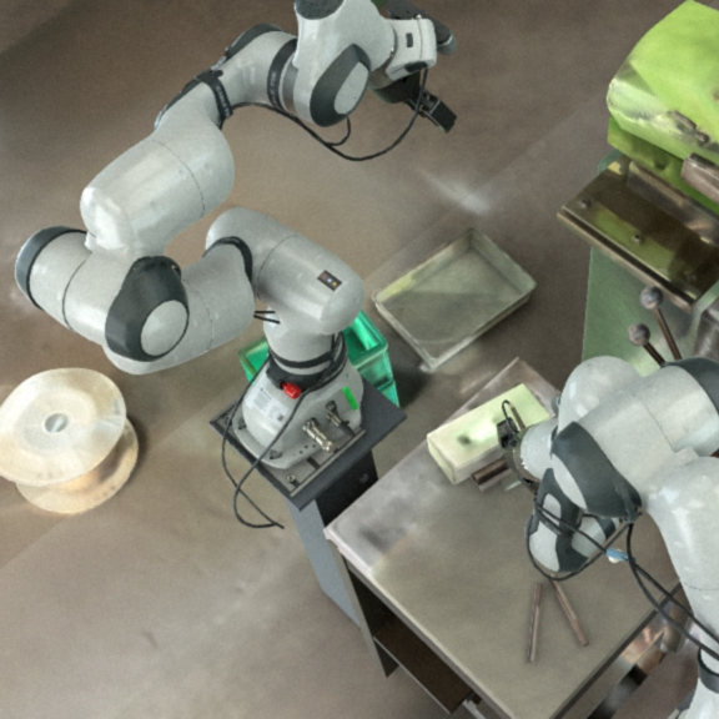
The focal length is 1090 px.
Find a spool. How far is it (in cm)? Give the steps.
Location: (54, 431)
Endpoints: (69, 368), (69, 513)
Span in pixels = 513 − 368 = 145 px
Physical span ≈ 34.6 cm
Depth = focal length × physical span / span in pixels = 1090 × 34.6 / 145 = 260.1 cm
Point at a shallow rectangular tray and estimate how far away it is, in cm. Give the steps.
Location: (474, 295)
Endpoints: (399, 333), (507, 254)
Span in pixels = √((507 − 399)² + (333 − 254)²) = 134 px
Physical span ≈ 36.1 cm
Depth = focal length × physical span / span in pixels = 1090 × 36.1 / 134 = 293.6 cm
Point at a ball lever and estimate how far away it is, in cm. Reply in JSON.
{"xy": [653, 297], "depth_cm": 185.0}
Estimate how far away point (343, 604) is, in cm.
238.6
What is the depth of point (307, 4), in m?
1.359
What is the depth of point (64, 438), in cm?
252.4
